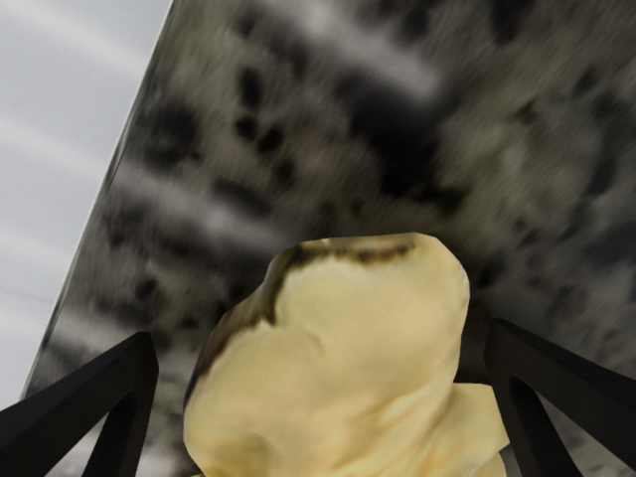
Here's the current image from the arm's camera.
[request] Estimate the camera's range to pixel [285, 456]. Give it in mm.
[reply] 93 mm
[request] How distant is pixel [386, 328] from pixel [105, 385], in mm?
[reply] 59 mm
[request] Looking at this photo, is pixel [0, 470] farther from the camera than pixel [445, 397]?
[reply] no
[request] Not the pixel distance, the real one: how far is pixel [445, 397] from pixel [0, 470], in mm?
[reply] 92 mm
